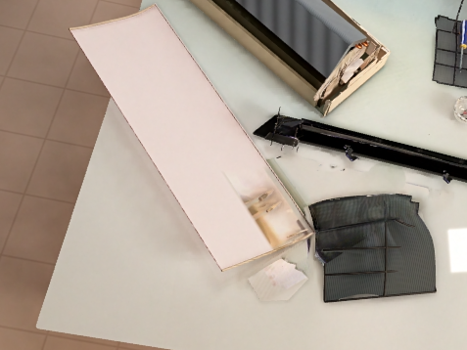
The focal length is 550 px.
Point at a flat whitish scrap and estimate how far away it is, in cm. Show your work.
Location: (273, 278)
Edges: (257, 295), (297, 270)
Size in the image = √((297 − 257)² + (295 − 270)²) = 47 px
Actual size ≈ 12.1 cm
Distance = focal length × actual size / size in the image = 550 × 12.1 / 47 = 141.6 cm
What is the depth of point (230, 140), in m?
1.529
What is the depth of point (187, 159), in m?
1.453
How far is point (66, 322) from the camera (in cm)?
129.1
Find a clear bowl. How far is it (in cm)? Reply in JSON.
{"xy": [459, 109], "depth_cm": 166.7}
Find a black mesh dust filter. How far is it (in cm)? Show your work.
Location: (360, 246)
Edges: (315, 251), (432, 240)
Size in the image = √((432 − 315)² + (251 − 240)²) = 118 px
Actual size ≈ 31.8 cm
Distance = focal length × actual size / size in the image = 550 × 31.8 / 118 = 148.2 cm
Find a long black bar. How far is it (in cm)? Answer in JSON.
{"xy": [332, 135], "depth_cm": 152.7}
